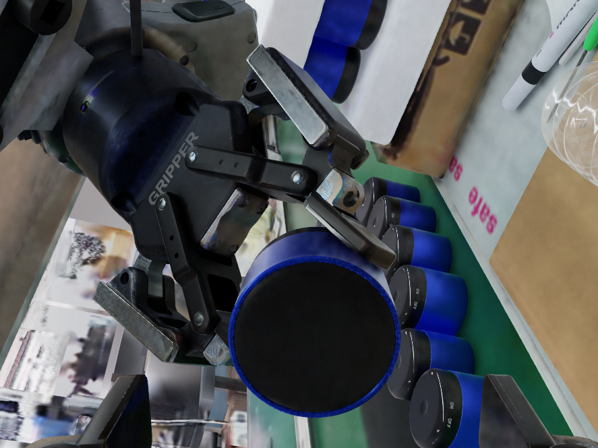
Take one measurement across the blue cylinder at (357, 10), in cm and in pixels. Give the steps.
Actual size ~ 5.3 cm
Edge pixels: (324, 0), (383, 19)
Apparent size = sqrt((383 - 324)**2 + (19 - 0)**2) = 62 px
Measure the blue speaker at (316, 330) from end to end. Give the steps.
Actual size ~ 6.1 cm
Edge pixels: (244, 278), (386, 381)
Apparent size = sqrt((386 - 244)**2 + (381 - 278)**2) = 175 px
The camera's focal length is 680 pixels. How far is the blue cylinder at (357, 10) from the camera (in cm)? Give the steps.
Depth = focal length * actual size / apparent size = 680 * 5.3 / 62 = 58.1 cm
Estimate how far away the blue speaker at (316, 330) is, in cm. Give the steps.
Depth = focal length * actual size / apparent size = 680 * 6.1 / 175 = 23.7 cm
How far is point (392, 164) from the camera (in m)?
0.64
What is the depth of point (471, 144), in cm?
60.3
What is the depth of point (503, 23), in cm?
57.0
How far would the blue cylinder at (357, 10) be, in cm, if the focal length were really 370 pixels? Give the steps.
Depth = focal length * actual size / apparent size = 370 * 5.3 / 62 = 31.6 cm
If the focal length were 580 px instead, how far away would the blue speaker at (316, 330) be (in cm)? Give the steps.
Depth = focal length * actual size / apparent size = 580 * 6.1 / 175 = 20.2 cm
